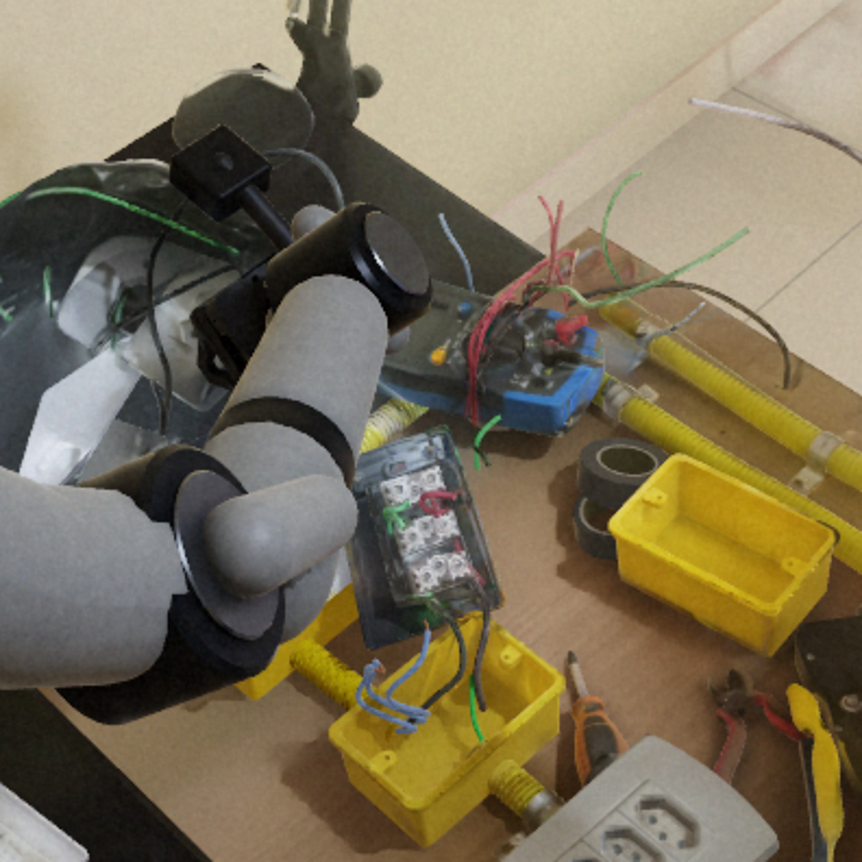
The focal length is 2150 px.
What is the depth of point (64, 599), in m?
0.68
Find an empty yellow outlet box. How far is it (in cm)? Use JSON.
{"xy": [675, 540], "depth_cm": 119.6}
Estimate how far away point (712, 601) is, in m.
1.13
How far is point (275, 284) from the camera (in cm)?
101.9
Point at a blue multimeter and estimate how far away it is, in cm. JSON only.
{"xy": [530, 384], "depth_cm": 122.6}
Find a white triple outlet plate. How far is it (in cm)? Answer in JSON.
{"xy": [678, 834], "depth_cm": 101.6}
